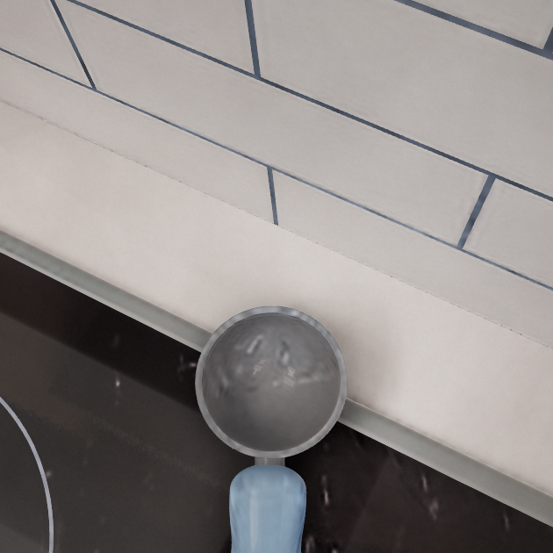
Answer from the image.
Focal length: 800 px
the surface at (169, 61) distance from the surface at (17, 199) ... 86 millimeters.
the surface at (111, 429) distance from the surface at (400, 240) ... 88 millimeters.
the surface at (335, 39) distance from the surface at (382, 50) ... 9 millimeters.
